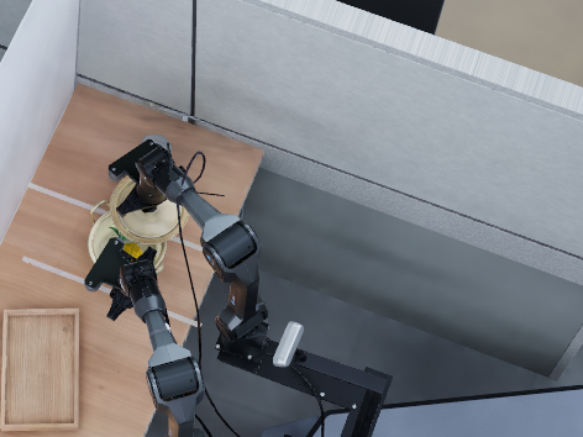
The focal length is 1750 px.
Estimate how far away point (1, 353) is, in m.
3.659
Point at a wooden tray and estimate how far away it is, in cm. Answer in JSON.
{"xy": [26, 346], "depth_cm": 365.5}
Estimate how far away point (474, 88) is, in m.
3.257
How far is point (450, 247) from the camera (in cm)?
394.6
